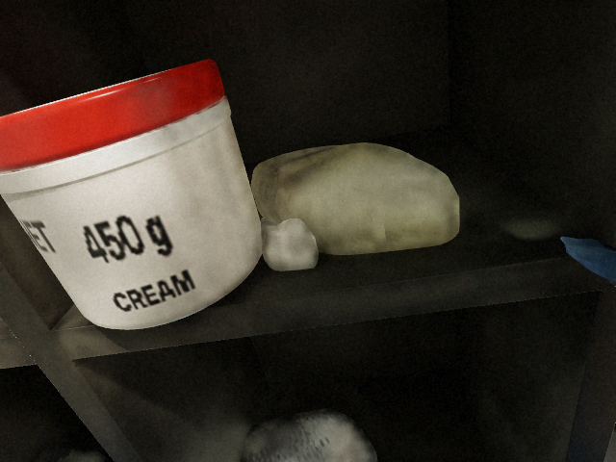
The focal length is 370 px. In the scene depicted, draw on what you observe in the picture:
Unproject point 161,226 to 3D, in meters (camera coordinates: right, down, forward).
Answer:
(-0.053, -0.002, 0.134)

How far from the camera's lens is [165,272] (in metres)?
0.141

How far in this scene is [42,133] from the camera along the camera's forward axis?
0.111 metres

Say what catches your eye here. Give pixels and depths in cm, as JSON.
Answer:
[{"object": "small wad", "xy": [277, 252], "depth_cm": 16.8}, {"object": "tub", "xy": [167, 141], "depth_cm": 12.6}, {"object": "blue plastic bag", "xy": [605, 266], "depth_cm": 10.2}]

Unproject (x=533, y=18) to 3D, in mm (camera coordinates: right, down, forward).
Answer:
(99, -93, 163)

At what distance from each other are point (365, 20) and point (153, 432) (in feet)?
1.043

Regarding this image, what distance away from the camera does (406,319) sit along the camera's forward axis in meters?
0.418

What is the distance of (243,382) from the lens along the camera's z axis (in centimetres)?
39.6

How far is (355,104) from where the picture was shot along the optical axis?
307 mm

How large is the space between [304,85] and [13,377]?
441 millimetres

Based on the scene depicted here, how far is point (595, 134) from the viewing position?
0.136 metres

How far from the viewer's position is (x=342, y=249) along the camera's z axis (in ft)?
0.564

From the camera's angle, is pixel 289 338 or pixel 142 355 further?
pixel 289 338

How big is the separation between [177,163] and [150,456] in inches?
7.54

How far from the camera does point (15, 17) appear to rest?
7.03 inches

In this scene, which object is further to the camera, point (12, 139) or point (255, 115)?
point (255, 115)

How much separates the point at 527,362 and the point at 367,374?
25.9cm

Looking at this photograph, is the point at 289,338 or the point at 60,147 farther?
the point at 289,338
